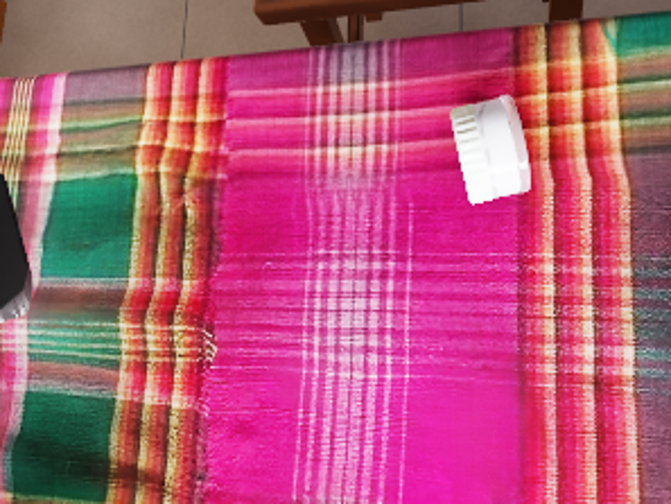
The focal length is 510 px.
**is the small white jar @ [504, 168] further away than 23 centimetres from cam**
no

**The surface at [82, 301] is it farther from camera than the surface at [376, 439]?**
yes

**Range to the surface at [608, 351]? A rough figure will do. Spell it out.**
fourteen centimetres

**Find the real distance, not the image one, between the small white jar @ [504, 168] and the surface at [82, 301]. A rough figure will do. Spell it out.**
fifteen centimetres

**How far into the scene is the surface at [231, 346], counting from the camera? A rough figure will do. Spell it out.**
eighteen centimetres

